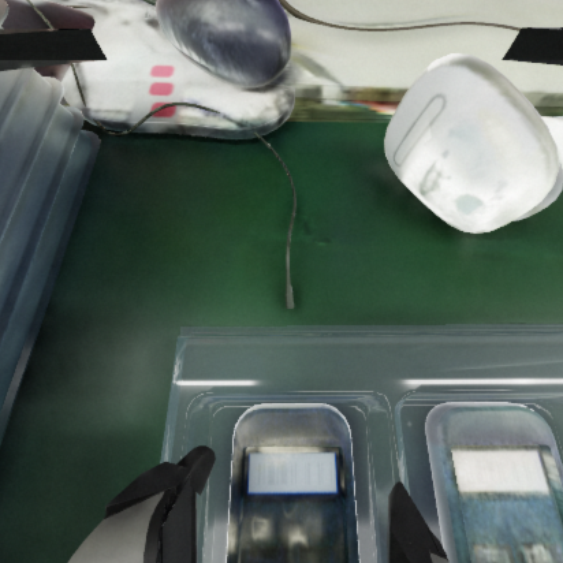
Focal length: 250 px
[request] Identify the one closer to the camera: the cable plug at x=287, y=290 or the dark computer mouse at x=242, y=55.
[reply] The cable plug.
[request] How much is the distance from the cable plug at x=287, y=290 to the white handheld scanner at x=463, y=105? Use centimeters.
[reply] 12.1 cm.
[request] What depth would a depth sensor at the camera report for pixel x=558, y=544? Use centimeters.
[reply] 9.1 cm.
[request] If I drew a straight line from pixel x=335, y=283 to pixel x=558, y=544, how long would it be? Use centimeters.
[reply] 14.2 cm.
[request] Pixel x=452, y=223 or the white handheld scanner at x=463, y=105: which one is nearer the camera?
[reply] The white handheld scanner at x=463, y=105.
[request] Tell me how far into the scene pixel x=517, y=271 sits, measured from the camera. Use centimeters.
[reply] 14.4 cm.
